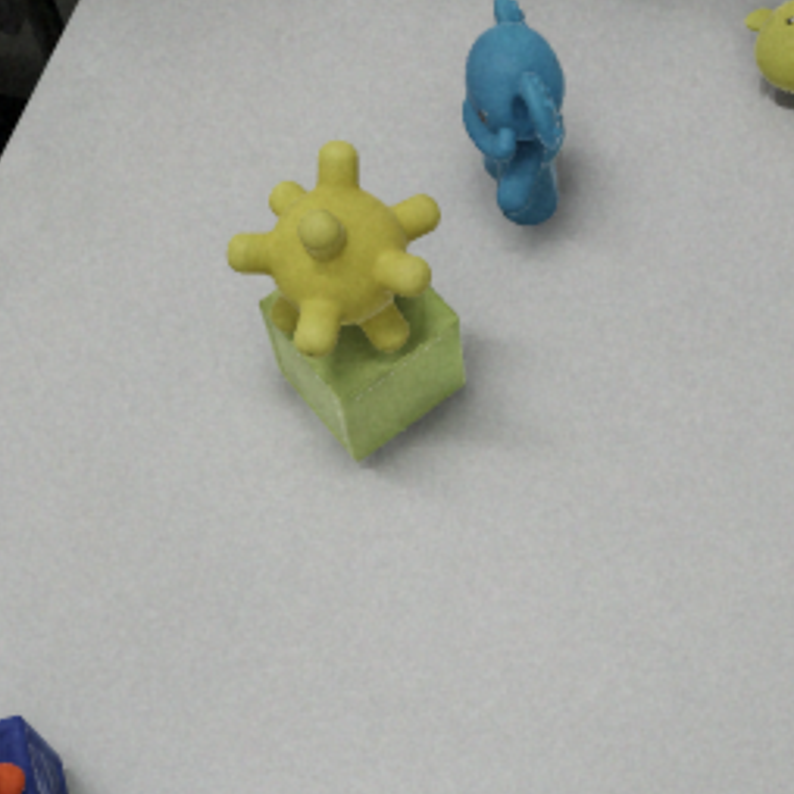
- How long does the blue toy at (504, 114) measure from end to end? Measure in cm. No need to be exact. Leave out the unit.
= 9
- Estimate the true distance between the yellow spiky toy at (326, 229) and the blue toy at (504, 114). Measure in cm. No need to be exact. Leave out the unit.
= 12
- Please tell me the depth of the yellow spiky toy at (326, 229) as seen from the camera. Measure in cm. No need to be exact. Leave out the unit.
= 53
